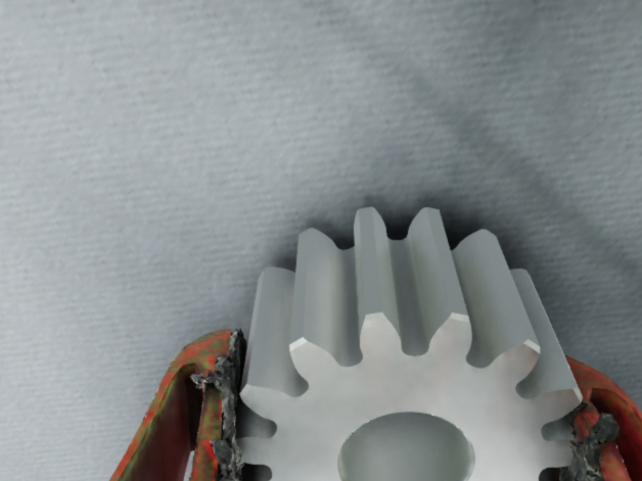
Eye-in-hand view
Prompt: how far between point <223, 213> and point <556, 127>
Answer in inches. Answer in JSON.
Response: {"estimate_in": 1.8}

Prompt: What is the depth value of point <292, 63>? Answer in inches. Answer in JSON.
Response: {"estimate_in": 3.7}

Prompt: Report the depth value at point <135, 338>. Answer in inches. Answer in JSON.
Response: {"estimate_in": 4.5}

Prompt: Tell me the distance from the viewpoint to point <71, 198>. Answer in inches. Answer in JSON.
Response: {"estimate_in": 4.1}

Prompt: How far is point <223, 213> from me, looking through this camera? Answer in inches. Answer in JSON.
Response: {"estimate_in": 4.1}

Prompt: Please compute the straight-line distance between point <439, 454> and point <71, 198>. Answer in inches. Answer in JSON.
Response: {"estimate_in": 2.4}

Prompt: Distance of point <556, 127> from the lens? Answer in inches. Answer in JSON.
Response: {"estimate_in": 3.9}

Prompt: What's the depth of point <439, 454> in this frame? Answer in inches. Answer in JSON.
Response: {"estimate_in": 3.7}

